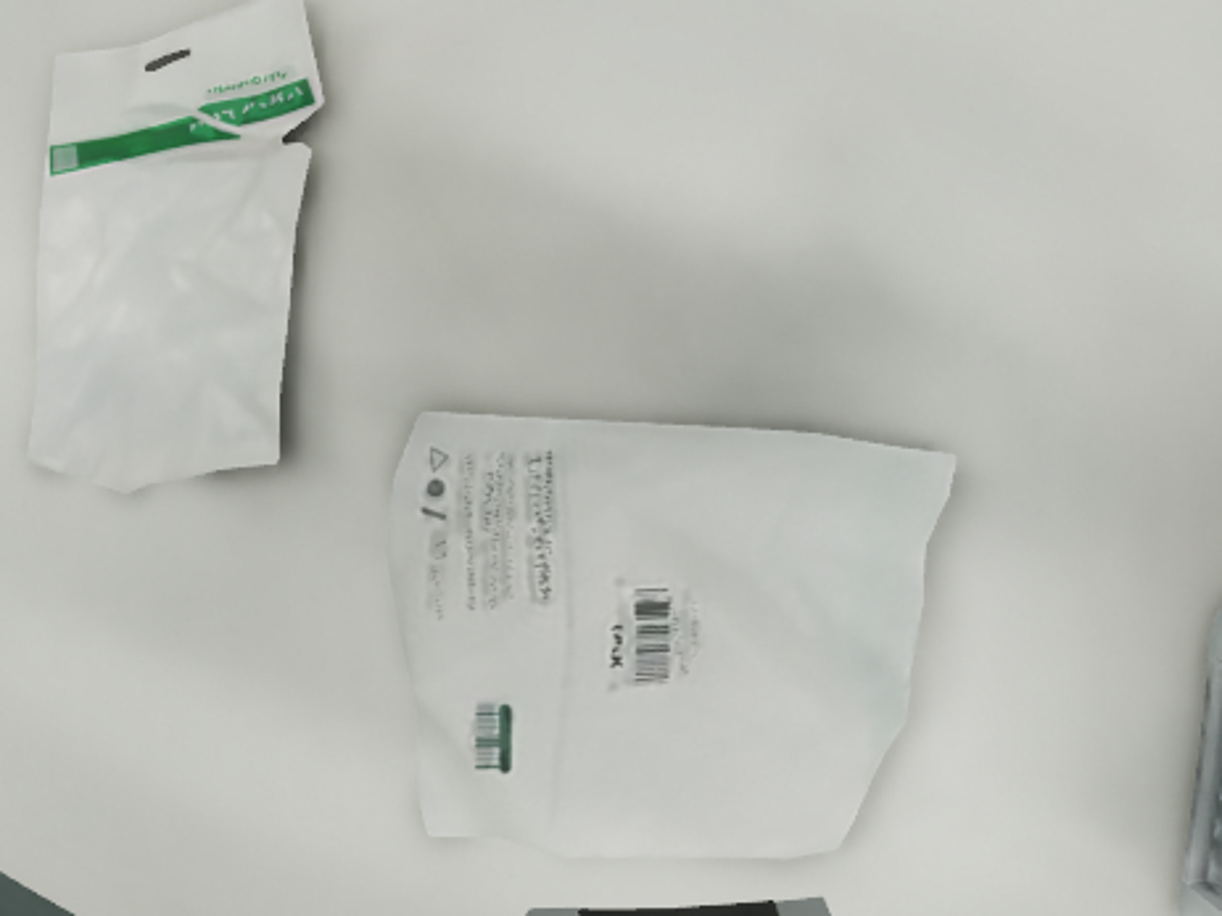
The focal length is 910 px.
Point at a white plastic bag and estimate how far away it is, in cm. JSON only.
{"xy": [629, 685], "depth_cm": 31.1}
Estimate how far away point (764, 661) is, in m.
0.303
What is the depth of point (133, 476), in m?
0.320
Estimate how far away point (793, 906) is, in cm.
7.9
